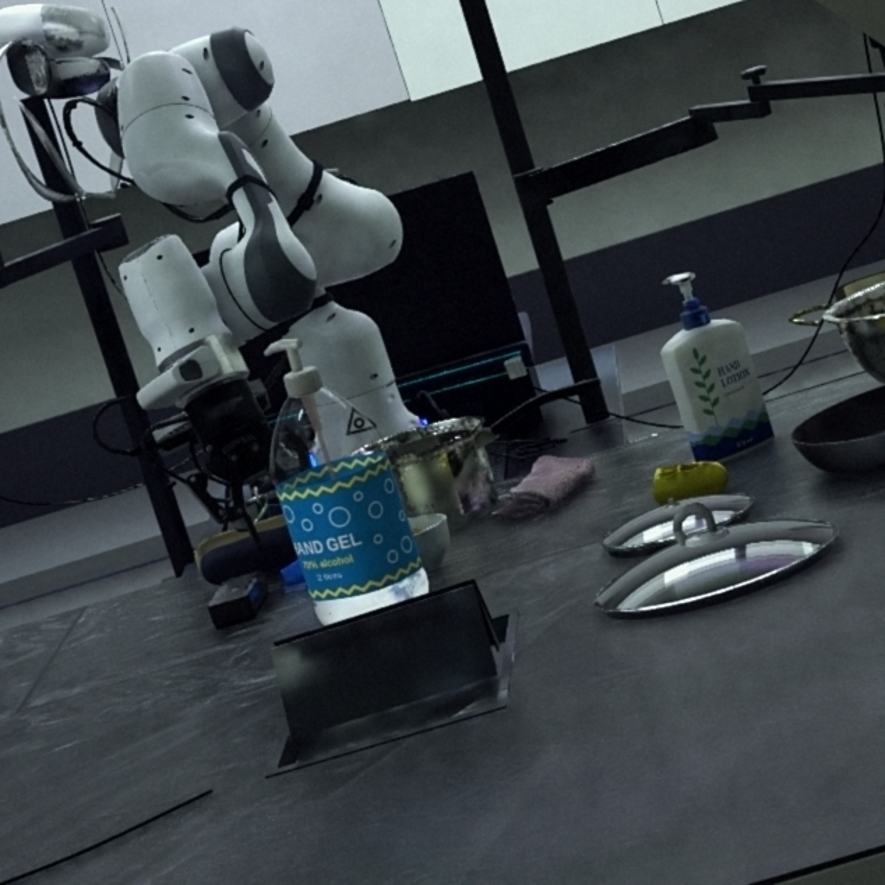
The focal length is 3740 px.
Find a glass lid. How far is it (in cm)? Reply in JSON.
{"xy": [655, 585], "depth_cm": 351.2}
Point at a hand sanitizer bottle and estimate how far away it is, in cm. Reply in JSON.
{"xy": [353, 550], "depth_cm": 382.2}
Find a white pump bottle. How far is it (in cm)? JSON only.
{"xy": [726, 418], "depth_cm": 411.0}
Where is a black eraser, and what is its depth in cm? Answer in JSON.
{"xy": [231, 606], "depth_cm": 406.5}
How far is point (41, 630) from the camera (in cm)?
439.9
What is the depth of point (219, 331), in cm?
400.7
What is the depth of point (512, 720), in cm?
327.6
